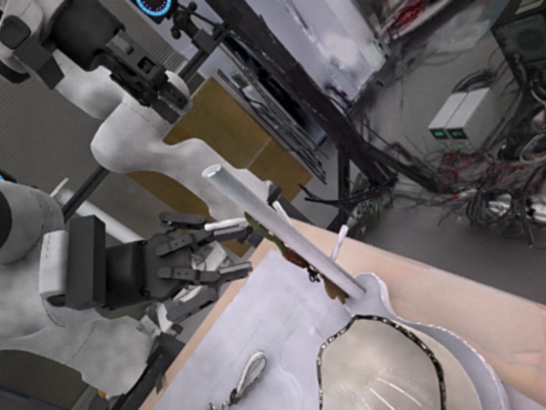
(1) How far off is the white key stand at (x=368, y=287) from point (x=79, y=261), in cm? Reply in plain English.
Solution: About 32.7 centimetres, straight-line.
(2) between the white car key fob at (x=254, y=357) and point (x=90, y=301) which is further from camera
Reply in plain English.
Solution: The white car key fob at (x=254, y=357) is farther.
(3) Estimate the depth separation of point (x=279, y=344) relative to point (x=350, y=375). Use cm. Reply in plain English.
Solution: Around 17.6 centimetres, I think.
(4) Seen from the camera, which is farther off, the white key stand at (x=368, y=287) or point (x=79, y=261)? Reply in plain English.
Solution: The more distant is the white key stand at (x=368, y=287).
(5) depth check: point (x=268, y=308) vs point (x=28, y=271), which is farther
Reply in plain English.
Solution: That's point (x=268, y=308).
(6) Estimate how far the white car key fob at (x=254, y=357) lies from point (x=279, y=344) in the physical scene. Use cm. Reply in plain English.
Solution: Looks like 4.6 centimetres.
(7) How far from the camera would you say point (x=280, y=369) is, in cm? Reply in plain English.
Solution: Around 46.4 centimetres.
